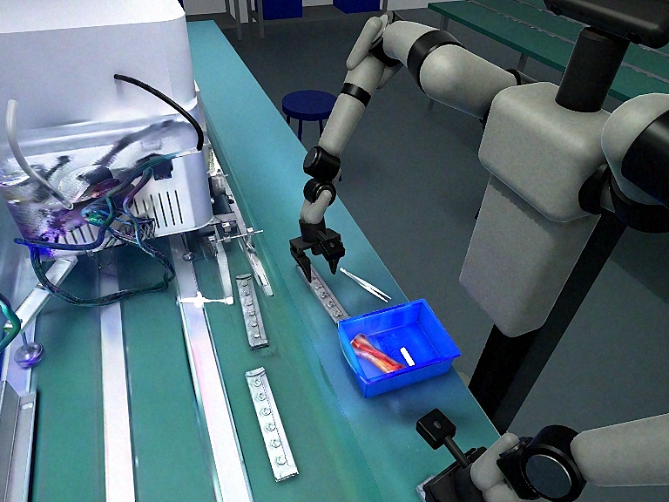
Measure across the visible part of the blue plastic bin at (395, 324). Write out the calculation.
Physical size ≈ 21.3 cm
Opposite edges: (347, 361), (445, 329)
Apparent size = sqrt((445 - 347)^2 + (361 - 329)^2) = 103 px
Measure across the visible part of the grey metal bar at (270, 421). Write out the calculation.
Physical size ≈ 21.7 cm
Opposite edges: (255, 369), (287, 479)
Apparent size = sqrt((287 - 255)^2 + (479 - 369)^2) = 115 px
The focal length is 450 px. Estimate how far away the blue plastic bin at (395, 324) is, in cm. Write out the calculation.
Depth = focal length * physical size / apparent size = 450 * 21.3 / 103 = 93.1 cm
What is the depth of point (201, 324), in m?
0.988
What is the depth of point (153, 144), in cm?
91.5
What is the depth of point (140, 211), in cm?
100.2
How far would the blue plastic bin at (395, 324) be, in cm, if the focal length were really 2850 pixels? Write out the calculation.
Depth = focal length * physical size / apparent size = 2850 * 21.3 / 103 = 589.4 cm
